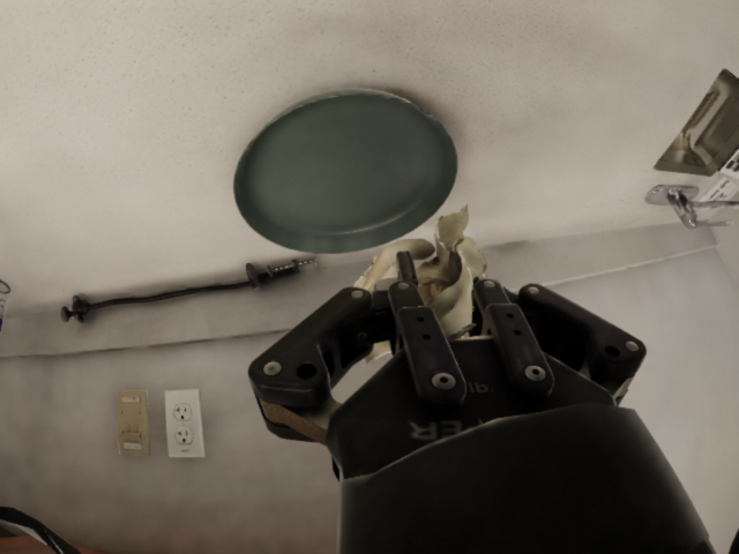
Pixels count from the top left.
Operator: How far does the note seen at (713, 192) sit from the spot at (457, 19)? Round it.
Robot: Best guess: 94 centimetres.
Operator: Estimate depth: the black clamp mount seen at (292, 270). Round it.
Robot: Close to 53 centimetres.
Operator: Find the difference in distance from the camera, the note seen at (713, 192) versus the spot at (280, 73). Round it.
Robot: The note seen at (713, 192) is 29 centimetres farther back.
Operator: Say the depth of the dark green plate seen at (353, 171). Round it.
Robot: I'd estimate 36 centimetres.
Operator: What distance separates the spot at (301, 176) from the camera? Round it.
Robot: The camera is 35 centimetres from the spot at (301, 176).
